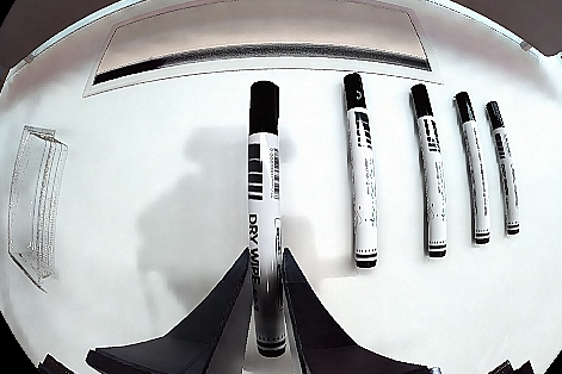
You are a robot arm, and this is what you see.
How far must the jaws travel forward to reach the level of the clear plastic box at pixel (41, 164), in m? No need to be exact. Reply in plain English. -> It's 0.07 meters.
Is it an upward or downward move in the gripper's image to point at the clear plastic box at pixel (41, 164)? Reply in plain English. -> Up, in its own frame.
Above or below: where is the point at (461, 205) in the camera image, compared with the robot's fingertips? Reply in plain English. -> In the camera image, the point at (461, 205) is above the robot's fingertips.
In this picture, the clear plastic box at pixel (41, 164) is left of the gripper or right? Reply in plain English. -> I'm going with left.
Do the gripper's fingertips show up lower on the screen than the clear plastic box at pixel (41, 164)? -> Yes.
